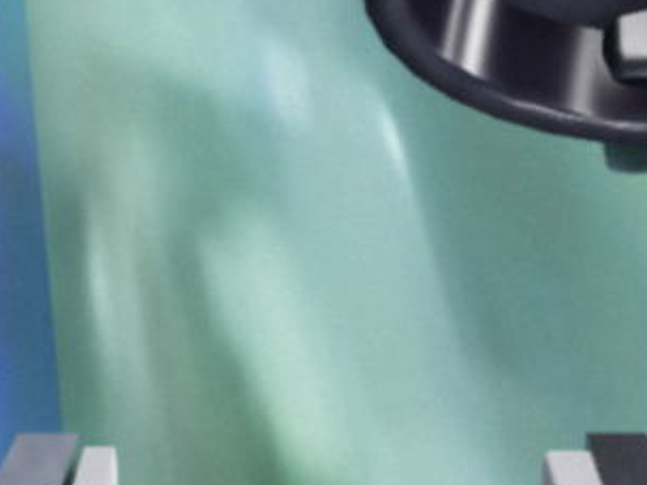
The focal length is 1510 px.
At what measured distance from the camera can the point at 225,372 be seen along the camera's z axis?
0.35m

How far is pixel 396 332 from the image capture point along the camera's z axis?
1.299 ft

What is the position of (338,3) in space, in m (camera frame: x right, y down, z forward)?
(0.005, -0.077, 0.485)

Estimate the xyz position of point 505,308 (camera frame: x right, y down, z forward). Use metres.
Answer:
(0.052, 0.019, 0.436)

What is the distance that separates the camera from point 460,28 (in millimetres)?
169

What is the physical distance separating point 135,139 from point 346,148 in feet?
0.26

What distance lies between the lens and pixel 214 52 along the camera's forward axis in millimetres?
423

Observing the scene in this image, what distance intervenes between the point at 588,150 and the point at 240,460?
0.799 feet

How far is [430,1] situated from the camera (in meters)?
0.16

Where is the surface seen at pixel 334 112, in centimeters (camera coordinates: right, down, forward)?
(0.3, -3.8, 44.3)

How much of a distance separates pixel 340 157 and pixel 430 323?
5.7cm

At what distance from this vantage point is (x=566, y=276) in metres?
0.47

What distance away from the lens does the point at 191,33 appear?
0.42 meters

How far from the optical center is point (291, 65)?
444mm

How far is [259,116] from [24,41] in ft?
0.26

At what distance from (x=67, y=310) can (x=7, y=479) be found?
0.23 meters

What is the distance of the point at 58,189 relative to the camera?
348 millimetres

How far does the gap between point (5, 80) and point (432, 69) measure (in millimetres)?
205
